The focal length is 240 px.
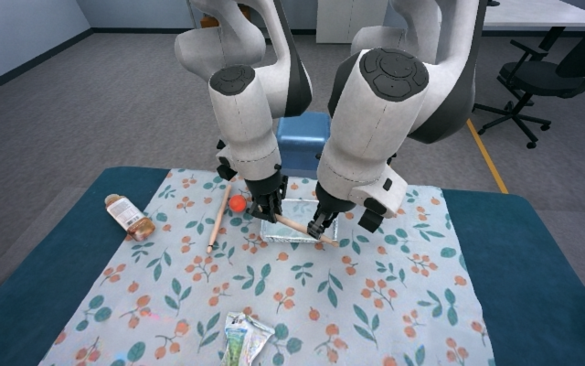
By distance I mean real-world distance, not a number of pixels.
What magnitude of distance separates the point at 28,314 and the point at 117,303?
0.652 ft

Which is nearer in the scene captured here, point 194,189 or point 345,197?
point 345,197

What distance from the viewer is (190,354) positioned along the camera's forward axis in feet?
1.636

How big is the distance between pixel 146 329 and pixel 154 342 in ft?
0.114

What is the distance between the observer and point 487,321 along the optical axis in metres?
0.532

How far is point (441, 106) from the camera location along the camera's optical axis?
295 millimetres

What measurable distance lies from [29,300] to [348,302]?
0.758 m

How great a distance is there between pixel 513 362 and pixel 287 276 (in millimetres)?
487

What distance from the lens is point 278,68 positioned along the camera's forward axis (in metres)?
0.425

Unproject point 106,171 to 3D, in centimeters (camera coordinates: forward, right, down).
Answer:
(85.6, -66.1, -4.1)

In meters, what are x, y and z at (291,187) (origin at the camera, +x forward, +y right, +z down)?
(0.791, -0.004, 0.014)

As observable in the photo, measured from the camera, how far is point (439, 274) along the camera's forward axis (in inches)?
23.53

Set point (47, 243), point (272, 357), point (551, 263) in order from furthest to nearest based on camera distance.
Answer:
point (47, 243) > point (551, 263) > point (272, 357)

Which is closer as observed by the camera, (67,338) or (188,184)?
(67,338)

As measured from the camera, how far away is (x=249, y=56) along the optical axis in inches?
27.27

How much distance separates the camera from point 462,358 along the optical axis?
48.8 centimetres

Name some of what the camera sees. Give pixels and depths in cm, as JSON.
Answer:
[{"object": "drink bottle", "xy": [137, 227], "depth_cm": 63.7}, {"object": "wooden stick", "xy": [213, 232], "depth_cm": 66.8}]

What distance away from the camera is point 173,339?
0.517 metres
